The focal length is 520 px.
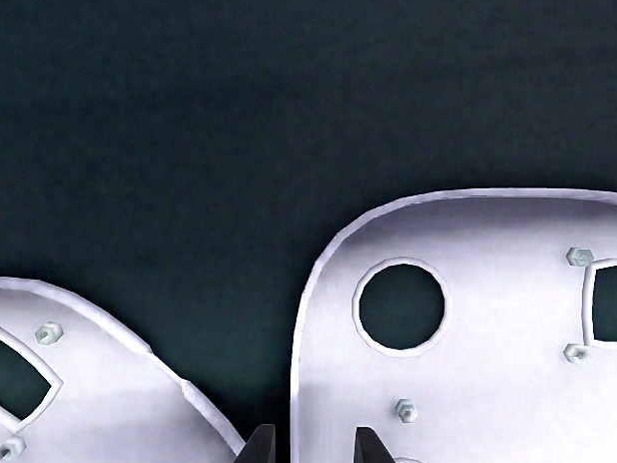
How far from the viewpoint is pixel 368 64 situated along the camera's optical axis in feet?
0.422

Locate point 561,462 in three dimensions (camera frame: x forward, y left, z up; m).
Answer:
(0.131, -0.064, -0.058)

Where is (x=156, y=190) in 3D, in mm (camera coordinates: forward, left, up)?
(130, 37, 10)

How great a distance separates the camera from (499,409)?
130mm

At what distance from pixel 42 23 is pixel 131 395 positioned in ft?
0.305

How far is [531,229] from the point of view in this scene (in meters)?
0.128

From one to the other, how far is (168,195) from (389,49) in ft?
0.214

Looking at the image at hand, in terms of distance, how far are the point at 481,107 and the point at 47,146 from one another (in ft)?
0.352

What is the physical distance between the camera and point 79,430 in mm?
130

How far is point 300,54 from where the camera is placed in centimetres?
12.8

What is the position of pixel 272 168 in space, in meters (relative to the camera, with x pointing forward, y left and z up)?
(0.130, 0.009, 0.016)

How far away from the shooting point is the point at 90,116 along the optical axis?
0.129 meters

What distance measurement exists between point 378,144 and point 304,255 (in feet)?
0.108

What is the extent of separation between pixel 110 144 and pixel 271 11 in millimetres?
51

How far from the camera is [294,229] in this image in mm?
131

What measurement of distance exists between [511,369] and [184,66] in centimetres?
11.0

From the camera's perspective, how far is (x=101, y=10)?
0.128 metres

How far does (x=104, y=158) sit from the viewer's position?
0.425 feet
